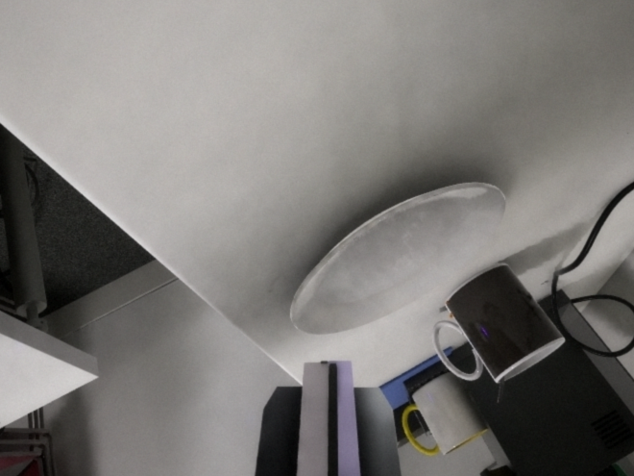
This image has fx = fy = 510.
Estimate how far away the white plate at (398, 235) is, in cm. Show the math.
Physical size ≈ 18.4 cm
Opposite edges: (292, 320), (503, 193)
Apparent size = √((503 - 292)² + (320 - 193)²) = 246 px
Depth = focal length · physical size / apparent size = 510 · 18.4 / 246 = 38.1 cm
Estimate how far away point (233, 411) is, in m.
1.563
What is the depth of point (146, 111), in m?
0.201
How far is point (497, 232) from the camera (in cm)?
50.3
